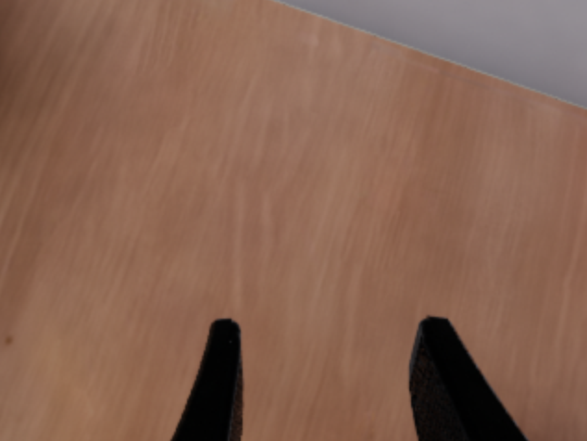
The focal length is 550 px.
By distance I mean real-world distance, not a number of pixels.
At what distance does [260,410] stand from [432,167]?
0.168 metres

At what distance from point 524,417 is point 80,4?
0.347 metres

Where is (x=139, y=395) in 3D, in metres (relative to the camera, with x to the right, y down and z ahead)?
(-0.081, 0.090, 0.294)

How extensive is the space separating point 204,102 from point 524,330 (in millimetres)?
224

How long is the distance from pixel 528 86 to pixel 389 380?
0.649 feet

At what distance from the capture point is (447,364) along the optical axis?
10.8 centimetres

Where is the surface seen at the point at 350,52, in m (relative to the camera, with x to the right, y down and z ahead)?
(0.035, -0.104, 0.338)

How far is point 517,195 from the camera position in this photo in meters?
0.339

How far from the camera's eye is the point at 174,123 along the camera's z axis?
1.038 feet

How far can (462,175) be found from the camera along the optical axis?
33.6 cm

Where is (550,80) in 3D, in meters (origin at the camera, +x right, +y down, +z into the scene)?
(0.153, -0.085, 0.337)

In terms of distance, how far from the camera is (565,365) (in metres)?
0.327

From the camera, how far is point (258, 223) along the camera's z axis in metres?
0.315

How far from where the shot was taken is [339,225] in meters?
0.321

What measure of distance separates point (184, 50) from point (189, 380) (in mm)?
188

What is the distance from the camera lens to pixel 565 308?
13.08 inches

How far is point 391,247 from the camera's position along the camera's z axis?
324mm
